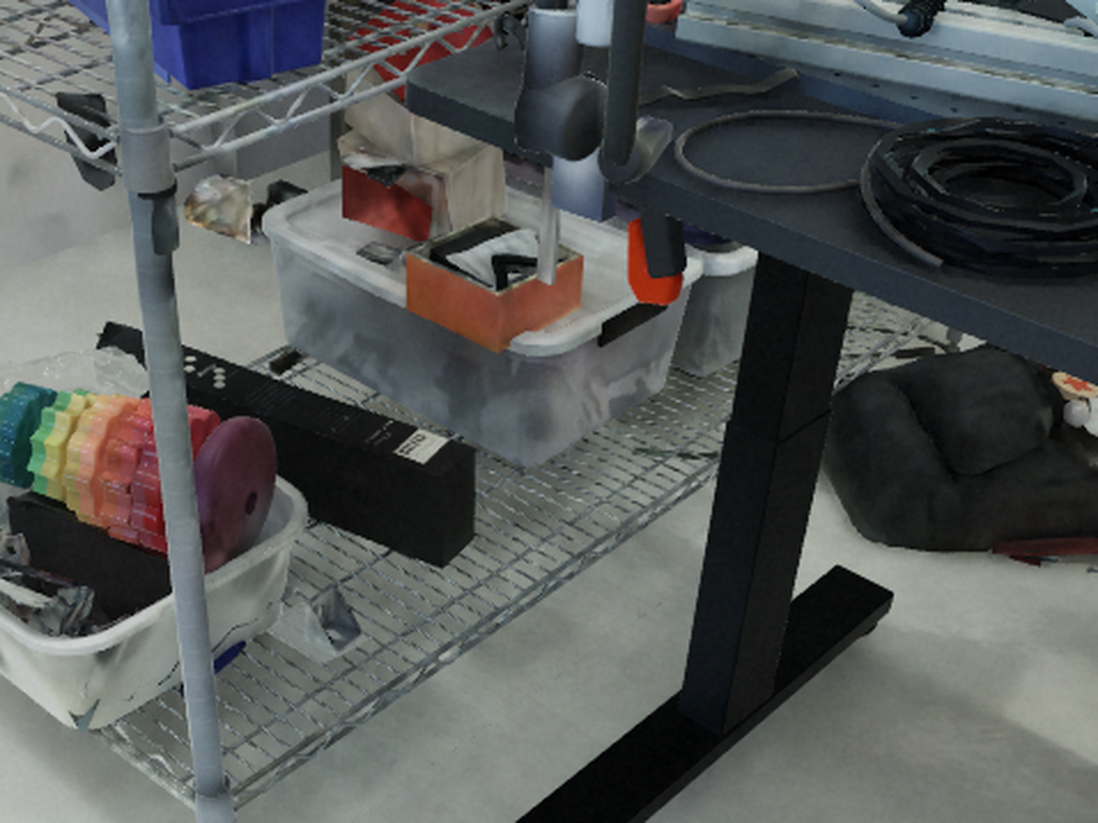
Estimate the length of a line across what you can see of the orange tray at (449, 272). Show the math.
Physical span: about 17.0 cm
Opposite edges: (421, 246), (567, 316)
Apparent span = sqrt((567 - 421)^2 + (316 - 246)^2) = 162 px
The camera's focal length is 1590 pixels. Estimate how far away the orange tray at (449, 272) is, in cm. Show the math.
Distance = focal length * physical span / apparent span = 1590 * 17.0 / 162 = 166.9 cm
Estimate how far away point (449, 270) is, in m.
1.631
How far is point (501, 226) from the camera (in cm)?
172.5
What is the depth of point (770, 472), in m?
1.287
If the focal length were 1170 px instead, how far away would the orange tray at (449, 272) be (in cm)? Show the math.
Distance = focal length * physical span / apparent span = 1170 * 17.0 / 162 = 122.8 cm
